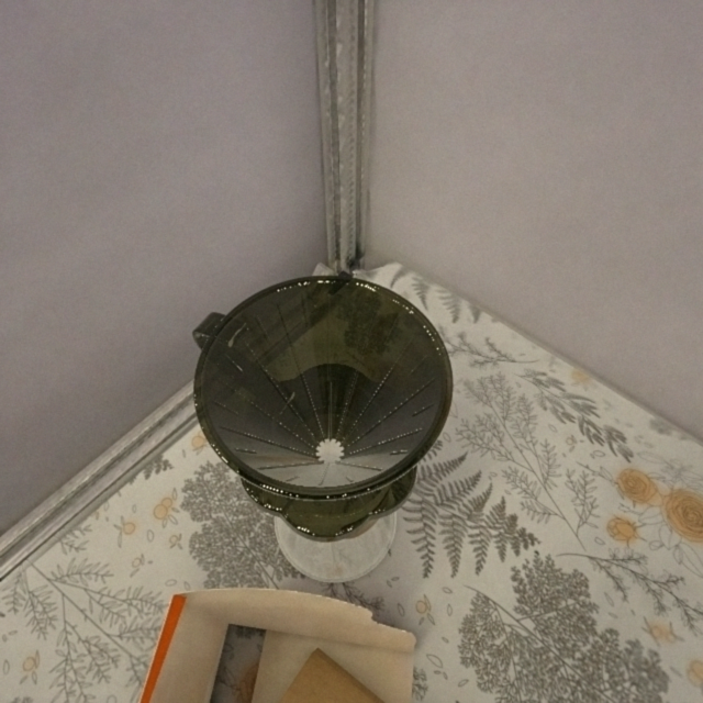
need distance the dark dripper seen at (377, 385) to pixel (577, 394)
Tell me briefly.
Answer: Approximately 10.4 in.
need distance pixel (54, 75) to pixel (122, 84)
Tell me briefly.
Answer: Approximately 1.5 in.
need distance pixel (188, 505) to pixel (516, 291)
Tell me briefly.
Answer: Approximately 12.7 in.
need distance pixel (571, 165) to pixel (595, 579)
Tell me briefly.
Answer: Approximately 11.3 in.
